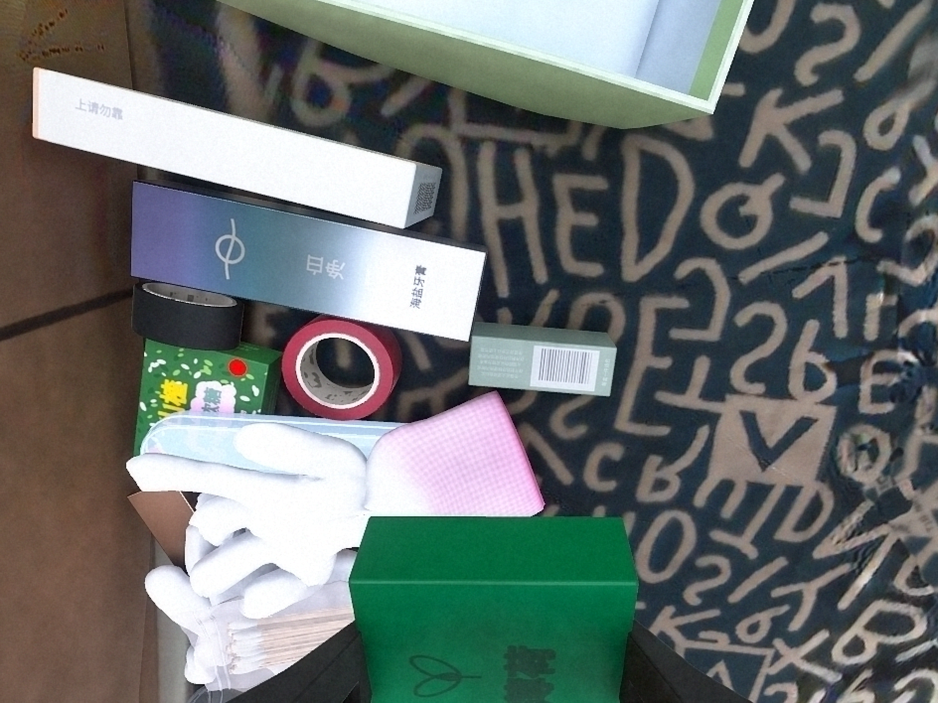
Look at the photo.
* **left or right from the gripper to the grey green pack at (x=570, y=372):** Right
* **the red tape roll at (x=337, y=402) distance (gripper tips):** 13.0 centimetres
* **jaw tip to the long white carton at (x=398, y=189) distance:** 12.2 centimetres
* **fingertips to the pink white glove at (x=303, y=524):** 11.9 centimetres
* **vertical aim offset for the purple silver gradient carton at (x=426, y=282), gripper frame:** 7.8 centimetres up
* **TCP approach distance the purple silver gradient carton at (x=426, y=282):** 9.6 centimetres
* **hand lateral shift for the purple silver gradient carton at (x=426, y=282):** 3.0 centimetres left
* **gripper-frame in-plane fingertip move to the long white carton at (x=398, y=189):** 3.0 centimetres left; 10.9 centimetres up
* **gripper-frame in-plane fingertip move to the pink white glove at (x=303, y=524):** 8.0 centimetres left; 1.9 centimetres down
